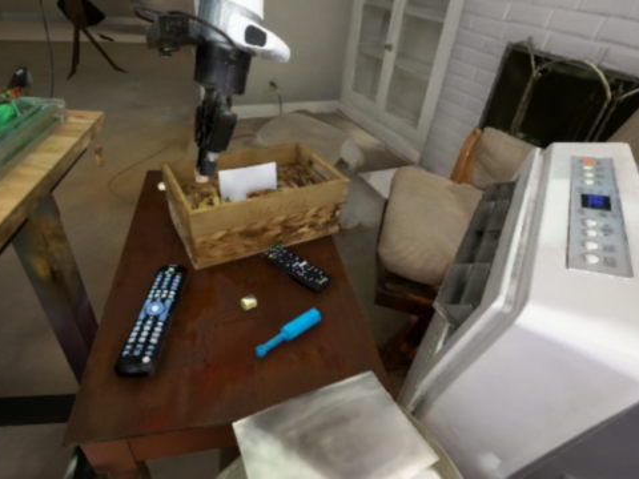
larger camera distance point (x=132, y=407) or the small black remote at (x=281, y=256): The small black remote at (x=281, y=256).
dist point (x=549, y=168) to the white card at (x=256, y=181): 53.4 centimeters.
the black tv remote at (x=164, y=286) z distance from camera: 57.2 centimeters.
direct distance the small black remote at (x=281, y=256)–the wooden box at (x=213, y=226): 13.0 centimeters.
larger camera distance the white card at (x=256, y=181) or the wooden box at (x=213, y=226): The white card.
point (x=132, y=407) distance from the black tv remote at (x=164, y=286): 17.9 centimeters.
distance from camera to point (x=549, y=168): 54.7 centimeters.
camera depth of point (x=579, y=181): 49.6 centimeters.
